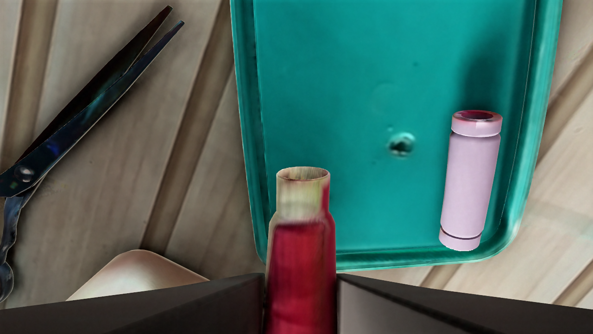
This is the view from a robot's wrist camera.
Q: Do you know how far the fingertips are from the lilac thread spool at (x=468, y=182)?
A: 6.6 centimeters.
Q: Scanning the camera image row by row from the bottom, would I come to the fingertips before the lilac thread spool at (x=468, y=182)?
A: Yes.
